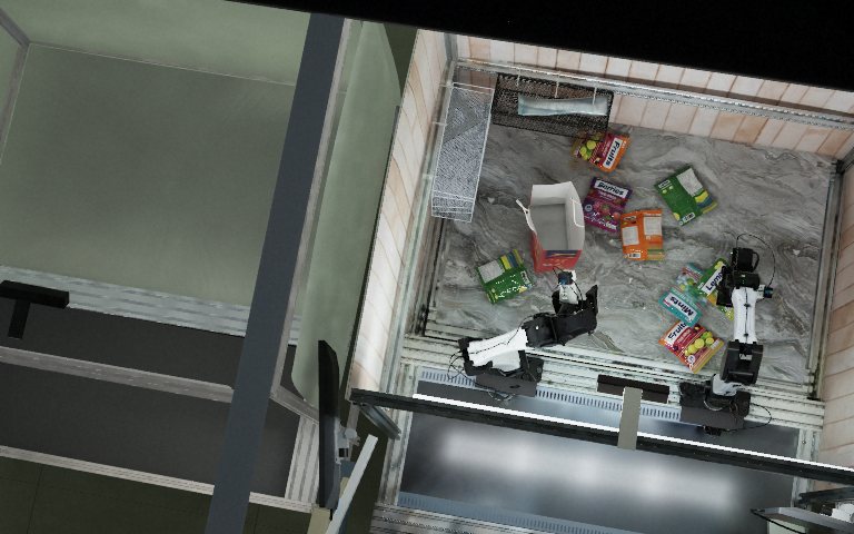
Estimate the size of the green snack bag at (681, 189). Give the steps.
Real size ≈ 14.9 cm
Edges: (672, 174), (699, 215)
Size in the image = √((699 - 672)² + (215 - 174)²) = 49 px
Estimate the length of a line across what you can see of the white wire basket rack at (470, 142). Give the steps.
Real size ≈ 12.4 cm
Edges: (439, 148), (483, 156)
Size in the image = √((483 - 439)² + (156 - 148)²) = 45 px
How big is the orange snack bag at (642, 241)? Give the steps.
Real size ≈ 15.2 cm
Edges: (641, 210), (643, 259)
Size in the image = √((643 - 641)² + (259 - 210)²) = 49 px
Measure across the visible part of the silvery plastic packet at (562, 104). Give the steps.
Real size ≈ 25.1 cm
Edges: (518, 104), (608, 105)
Size in the image = √((608 - 518)² + (105 - 104)²) = 90 px
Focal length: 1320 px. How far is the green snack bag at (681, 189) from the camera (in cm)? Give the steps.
Distance = focal length · real size / size in the image = 1320 · 14.9 / 49 = 401.4 cm
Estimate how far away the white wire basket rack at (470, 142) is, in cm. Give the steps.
Distance = focal length · real size / size in the image = 1320 · 12.4 / 45 = 363.7 cm
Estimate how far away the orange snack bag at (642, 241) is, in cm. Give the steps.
Distance = focal length · real size / size in the image = 1320 · 15.2 / 49 = 409.5 cm
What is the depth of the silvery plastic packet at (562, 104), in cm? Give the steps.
Distance = focal length · real size / size in the image = 1320 · 25.1 / 90 = 368.1 cm
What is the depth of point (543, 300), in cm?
397.0
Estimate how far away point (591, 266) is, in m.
3.983
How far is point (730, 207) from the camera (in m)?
3.995
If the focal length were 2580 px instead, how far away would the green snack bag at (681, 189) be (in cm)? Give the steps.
Distance = focal length · real size / size in the image = 2580 · 14.9 / 49 = 784.5 cm
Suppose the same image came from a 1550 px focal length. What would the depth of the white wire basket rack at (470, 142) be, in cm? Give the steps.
Distance = focal length · real size / size in the image = 1550 · 12.4 / 45 = 427.1 cm
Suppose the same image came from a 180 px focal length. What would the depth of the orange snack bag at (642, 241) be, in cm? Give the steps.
Distance = focal length · real size / size in the image = 180 · 15.2 / 49 = 55.8 cm
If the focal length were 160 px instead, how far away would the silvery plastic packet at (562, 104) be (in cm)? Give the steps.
Distance = focal length · real size / size in the image = 160 · 25.1 / 90 = 44.6 cm
